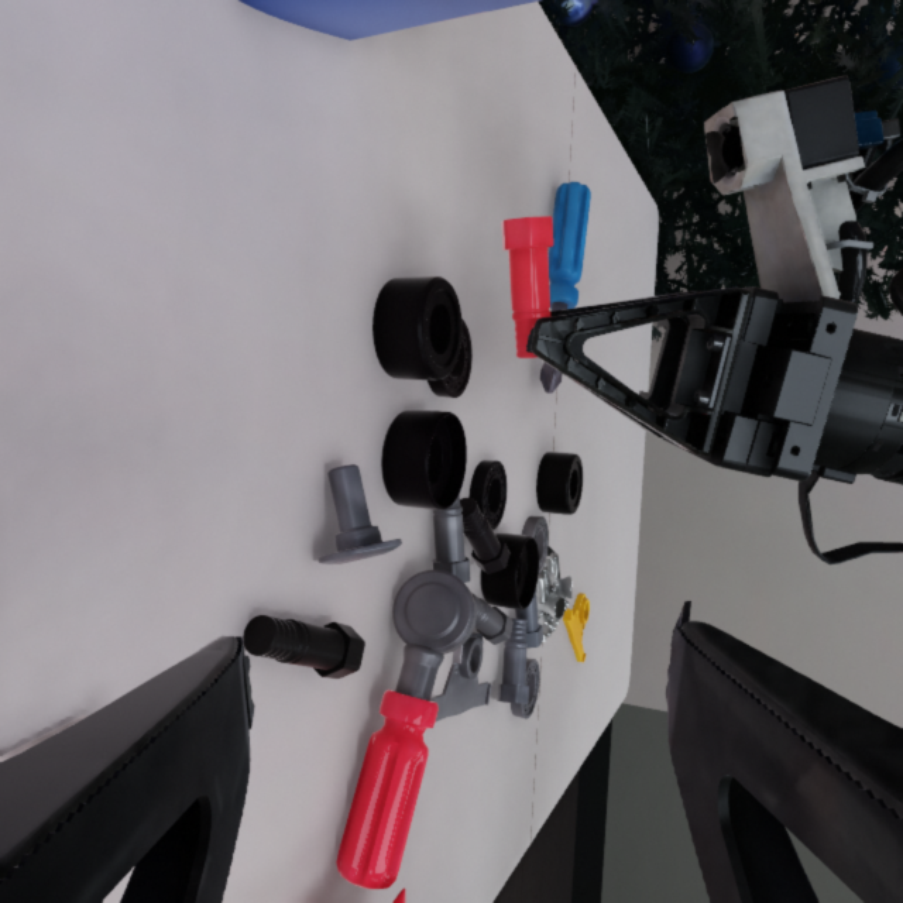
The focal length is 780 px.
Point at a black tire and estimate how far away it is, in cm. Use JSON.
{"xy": [425, 325], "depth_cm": 32.3}
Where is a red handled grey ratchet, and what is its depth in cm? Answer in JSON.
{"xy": [384, 810], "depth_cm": 32.3}
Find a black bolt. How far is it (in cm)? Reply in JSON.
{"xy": [274, 638], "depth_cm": 25.7}
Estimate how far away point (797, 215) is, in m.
0.28
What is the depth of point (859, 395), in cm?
28.9
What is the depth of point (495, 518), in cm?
46.3
